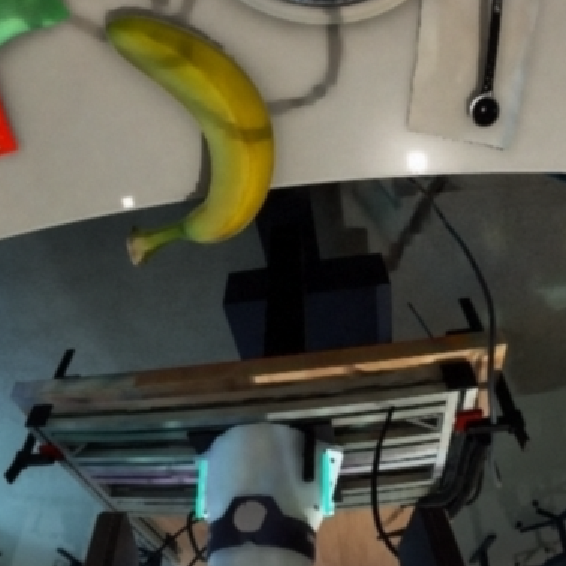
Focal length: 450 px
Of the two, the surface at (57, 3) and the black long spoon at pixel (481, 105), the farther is the black long spoon at pixel (481, 105).
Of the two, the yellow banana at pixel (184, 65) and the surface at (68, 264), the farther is the surface at (68, 264).
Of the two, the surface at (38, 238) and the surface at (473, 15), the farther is the surface at (38, 238).
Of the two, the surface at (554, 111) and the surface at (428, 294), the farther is the surface at (428, 294).
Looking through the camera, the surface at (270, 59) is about 263 mm away.
